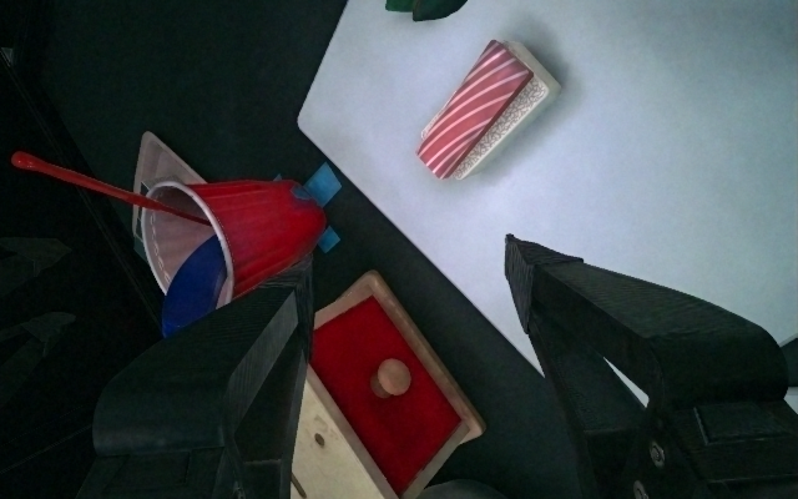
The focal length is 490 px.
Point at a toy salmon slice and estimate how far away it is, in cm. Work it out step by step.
Location: (459, 122)
Edges: (425, 163), (514, 55)
Apparent size = sqrt((514 - 425)**2 + (163 - 55)**2) = 140 px
Actual size ~ 7.5 cm
Depth = focal length * actual size / apparent size = 490 * 7.5 / 140 = 26.2 cm
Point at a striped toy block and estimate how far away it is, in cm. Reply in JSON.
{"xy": [498, 139], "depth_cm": 26.5}
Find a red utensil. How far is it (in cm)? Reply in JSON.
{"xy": [19, 157], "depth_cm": 24.2}
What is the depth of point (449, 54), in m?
0.291
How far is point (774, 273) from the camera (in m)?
0.230
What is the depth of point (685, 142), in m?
0.236
